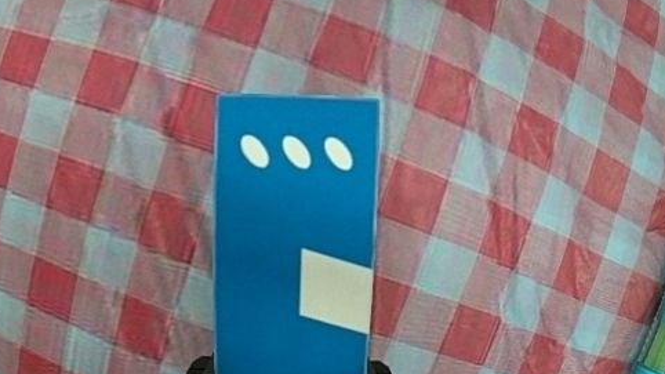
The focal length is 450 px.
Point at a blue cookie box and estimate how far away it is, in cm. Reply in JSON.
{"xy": [316, 331], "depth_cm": 11.7}
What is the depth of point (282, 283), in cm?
11.5
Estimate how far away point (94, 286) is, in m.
0.244
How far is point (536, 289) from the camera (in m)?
0.247
